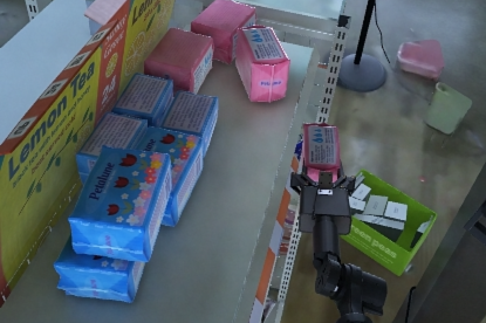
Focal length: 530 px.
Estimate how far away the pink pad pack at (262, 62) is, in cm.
114.4
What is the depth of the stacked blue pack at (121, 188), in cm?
72.1
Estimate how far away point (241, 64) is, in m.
1.11
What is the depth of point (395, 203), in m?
2.48
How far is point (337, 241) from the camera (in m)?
0.91
